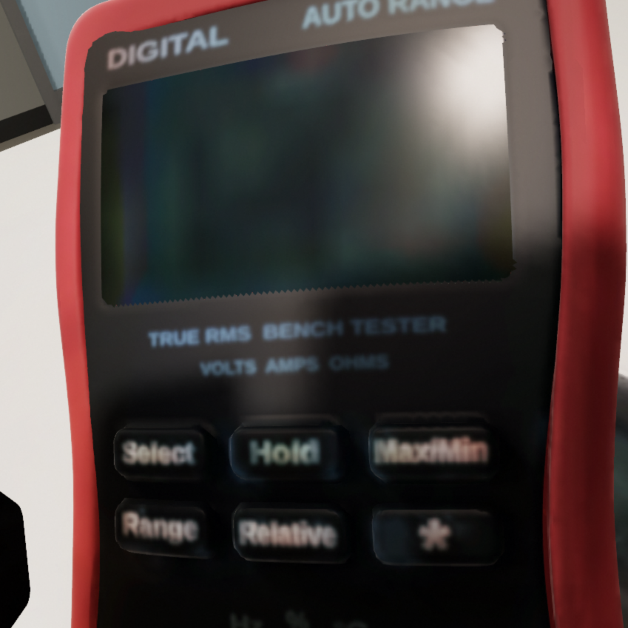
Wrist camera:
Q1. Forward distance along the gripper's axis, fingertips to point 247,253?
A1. around 0.021m

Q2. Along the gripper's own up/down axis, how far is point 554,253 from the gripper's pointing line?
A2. up 0.032m

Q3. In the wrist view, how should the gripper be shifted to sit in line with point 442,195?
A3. right 0.011m, up 0.038m

